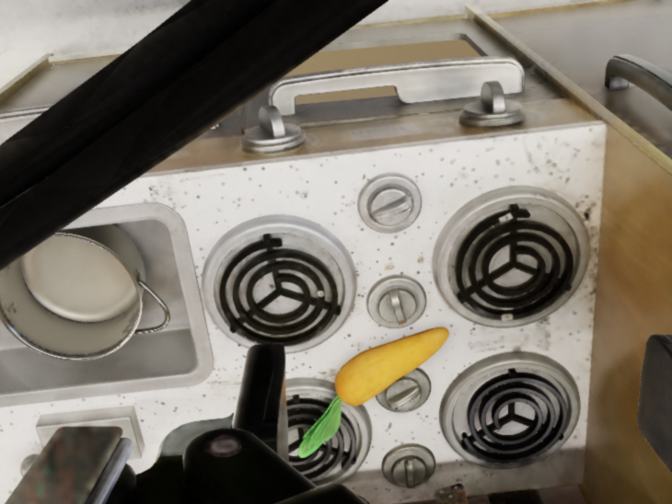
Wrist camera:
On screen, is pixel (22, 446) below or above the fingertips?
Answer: In the picture, pixel (22, 446) is below the fingertips.
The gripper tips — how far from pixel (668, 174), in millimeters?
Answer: Distance is 422 mm.
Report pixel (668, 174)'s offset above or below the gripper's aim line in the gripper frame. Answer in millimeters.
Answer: Shift 33 mm down.
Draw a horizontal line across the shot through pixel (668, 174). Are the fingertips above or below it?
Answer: The fingertips appear below pixel (668, 174) in the shot.
